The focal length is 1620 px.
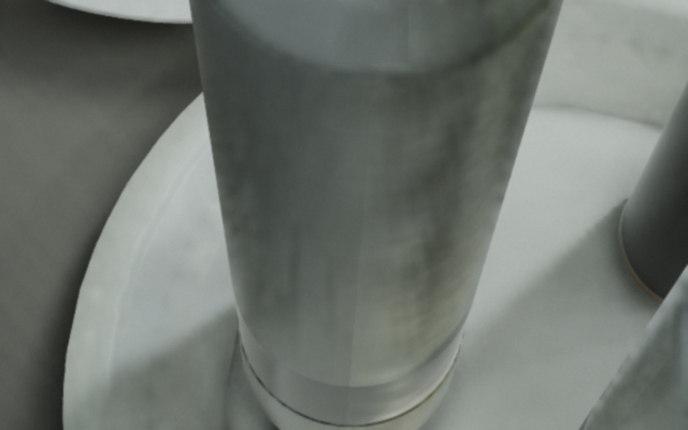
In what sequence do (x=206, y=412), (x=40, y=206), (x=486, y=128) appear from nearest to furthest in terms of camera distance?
1. (x=486, y=128)
2. (x=206, y=412)
3. (x=40, y=206)

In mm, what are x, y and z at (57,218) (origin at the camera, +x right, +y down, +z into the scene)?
(-72, 1, 408)

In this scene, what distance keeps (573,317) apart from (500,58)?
208mm

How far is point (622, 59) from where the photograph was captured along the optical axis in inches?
16.21

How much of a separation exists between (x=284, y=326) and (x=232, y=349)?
3.71 inches

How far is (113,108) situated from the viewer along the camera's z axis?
0.42 meters

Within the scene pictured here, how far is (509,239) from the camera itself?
405 mm

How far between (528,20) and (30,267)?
234mm

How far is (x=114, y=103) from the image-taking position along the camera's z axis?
0.42 m

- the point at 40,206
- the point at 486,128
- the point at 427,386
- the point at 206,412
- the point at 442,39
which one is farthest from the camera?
the point at 40,206

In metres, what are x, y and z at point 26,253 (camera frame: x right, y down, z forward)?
(-0.079, 0.010, 0.405)

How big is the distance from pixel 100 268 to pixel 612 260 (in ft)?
0.41

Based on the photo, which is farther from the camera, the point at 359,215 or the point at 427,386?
the point at 427,386

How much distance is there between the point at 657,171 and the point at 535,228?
2.10 inches

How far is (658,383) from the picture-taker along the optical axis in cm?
19.0

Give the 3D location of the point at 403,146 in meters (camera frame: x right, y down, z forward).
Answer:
(0.008, -0.009, 0.212)

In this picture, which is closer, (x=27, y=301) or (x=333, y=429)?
(x=333, y=429)

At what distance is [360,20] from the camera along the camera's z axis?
0.618 feet

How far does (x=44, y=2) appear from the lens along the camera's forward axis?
430mm

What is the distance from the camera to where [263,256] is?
0.889 feet

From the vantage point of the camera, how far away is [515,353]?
394mm

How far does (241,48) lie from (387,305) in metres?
0.09
